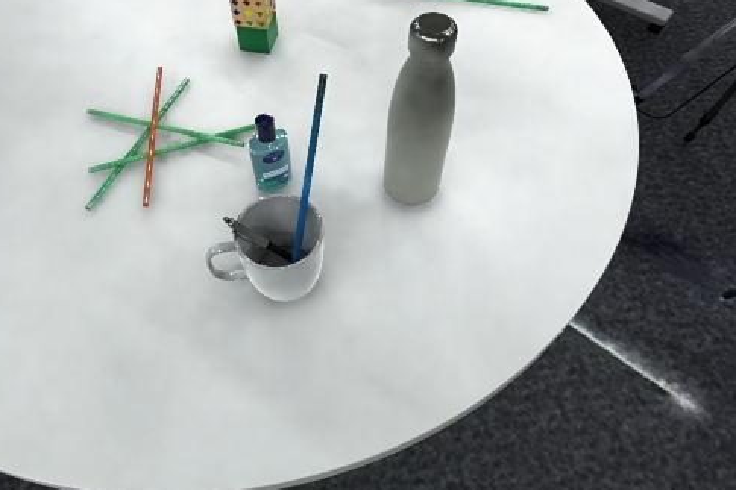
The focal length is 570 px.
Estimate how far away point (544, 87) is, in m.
0.818
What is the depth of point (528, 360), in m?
0.585
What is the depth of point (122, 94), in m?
0.865
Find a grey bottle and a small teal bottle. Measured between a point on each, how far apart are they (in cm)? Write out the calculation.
Grey bottle: at (430, 99), depth ≈ 56.3 cm
Small teal bottle: at (275, 155), depth ≈ 68.4 cm
Difference across the image ≈ 16.5 cm
Depth difference = 68.4 − 56.3 = 12.1 cm
Distance = √(difference across the image² + depth difference²) = √(16.5² + 12.1²) = 20.5 cm
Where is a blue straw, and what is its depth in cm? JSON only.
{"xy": [323, 85], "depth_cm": 56.2}
